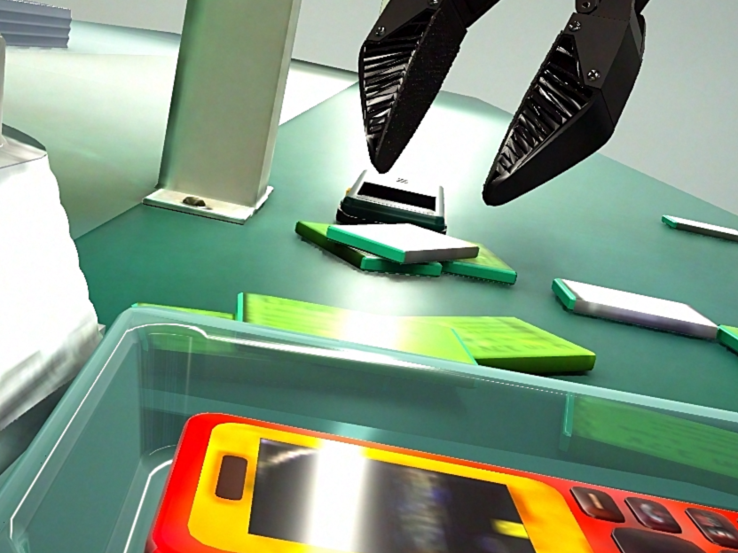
Q1. I'd like the distance from the camera to the metal post at [208, 131]. (Unit: metres)
A1. 0.435 metres.

Q2. I need to know which of the surface at [263, 151] and the white battery at [422, 249] is farther from the camera.
A2. The surface at [263, 151].

Q3. Depth to the surface at [182, 265], please. (Unit: metres)
A3. 0.323 metres.

Q4. Determine whether the surface at [65, 265] is positioned at a distance of less than 0.27 metres from the camera. Write 1 for yes and 0 for no.
A4. 1

Q5. Tell me: the surface at [415, 258] or the surface at [587, 513], which is nearer the camera?
A5. The surface at [587, 513].

Q6. Which object has the greater depth, the surface at [526, 163] or the surface at [45, 77]?
A6. The surface at [45, 77].

Q7. Calculate the distance from the surface at [526, 163] to the white battery at [422, 249]. (Unit: metres)
A7. 0.049 metres.

Q8. Straight-line distance, the metal post at [208, 131] to the surface at [587, 513] in metres?
A8. 0.311 metres.

